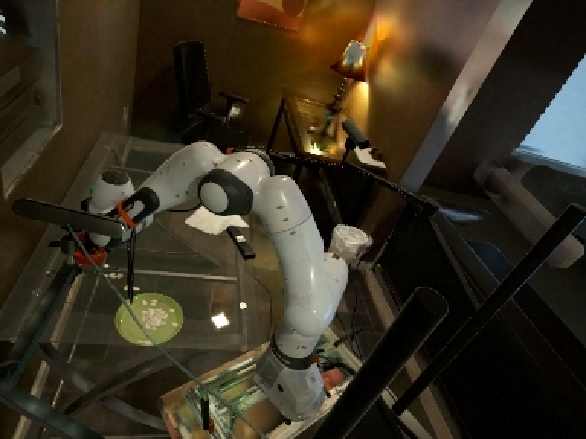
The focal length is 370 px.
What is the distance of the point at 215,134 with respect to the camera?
9.815 feet

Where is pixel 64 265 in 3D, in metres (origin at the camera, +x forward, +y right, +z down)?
(0.667, -0.413, 0.084)

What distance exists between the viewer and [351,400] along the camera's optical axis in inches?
16.47

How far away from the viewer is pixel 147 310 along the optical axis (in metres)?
1.11

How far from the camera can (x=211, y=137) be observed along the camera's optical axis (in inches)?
115.04

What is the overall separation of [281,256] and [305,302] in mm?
113

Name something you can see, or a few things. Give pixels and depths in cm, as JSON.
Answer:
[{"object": "black remote control", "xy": [247, 253], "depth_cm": 141.2}, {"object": "office chair", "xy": [188, 61], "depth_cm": 269.1}]

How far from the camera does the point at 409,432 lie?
1061 millimetres

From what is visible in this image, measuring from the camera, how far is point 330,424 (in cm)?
45.5

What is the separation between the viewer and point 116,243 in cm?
94.6

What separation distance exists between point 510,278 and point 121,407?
130.7cm

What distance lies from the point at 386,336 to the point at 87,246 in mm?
1071

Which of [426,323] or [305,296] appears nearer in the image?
[426,323]

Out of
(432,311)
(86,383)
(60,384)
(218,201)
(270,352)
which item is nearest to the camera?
(432,311)

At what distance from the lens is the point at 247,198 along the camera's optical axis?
2.511 ft

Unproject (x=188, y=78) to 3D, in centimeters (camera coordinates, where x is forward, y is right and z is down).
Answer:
(270.6, -76.7, -103.5)

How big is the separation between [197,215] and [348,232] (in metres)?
1.44
